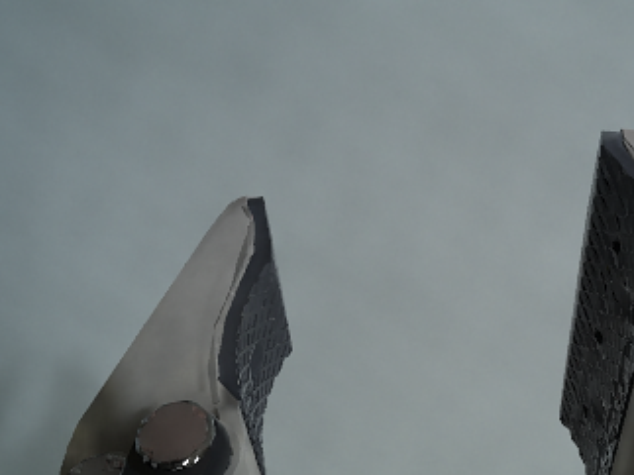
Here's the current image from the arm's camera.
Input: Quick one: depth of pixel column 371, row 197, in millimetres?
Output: approx. 765 mm
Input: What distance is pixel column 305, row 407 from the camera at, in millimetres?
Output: approx. 855 mm
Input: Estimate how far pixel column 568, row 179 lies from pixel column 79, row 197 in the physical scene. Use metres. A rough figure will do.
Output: approx. 0.44 m
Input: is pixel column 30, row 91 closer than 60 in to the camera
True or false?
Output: true
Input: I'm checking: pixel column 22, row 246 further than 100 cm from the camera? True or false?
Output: false
